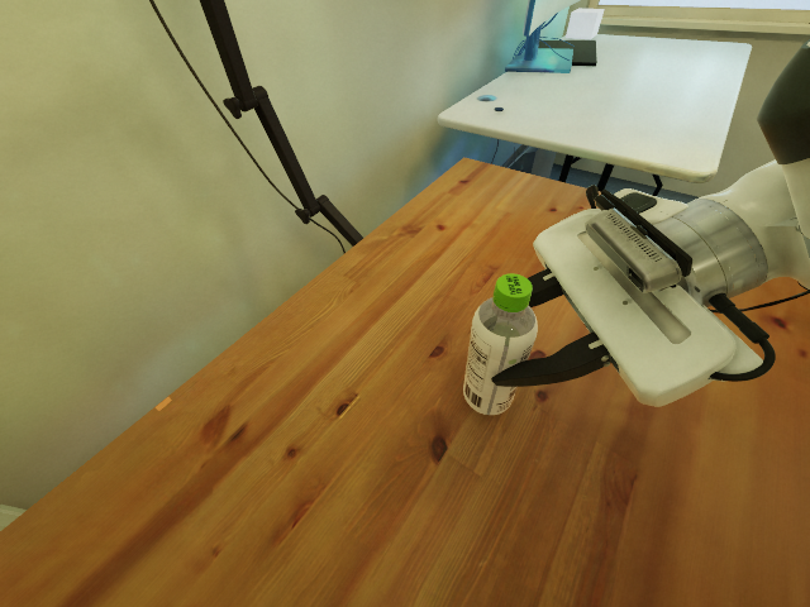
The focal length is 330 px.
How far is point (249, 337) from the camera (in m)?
0.541
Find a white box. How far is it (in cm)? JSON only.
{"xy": [592, 18], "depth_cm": 151.2}
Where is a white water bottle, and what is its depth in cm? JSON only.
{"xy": [494, 339], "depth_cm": 29.9}
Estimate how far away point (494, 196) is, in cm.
77.1
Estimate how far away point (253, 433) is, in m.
0.435
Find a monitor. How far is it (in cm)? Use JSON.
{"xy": [533, 56], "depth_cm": 134.0}
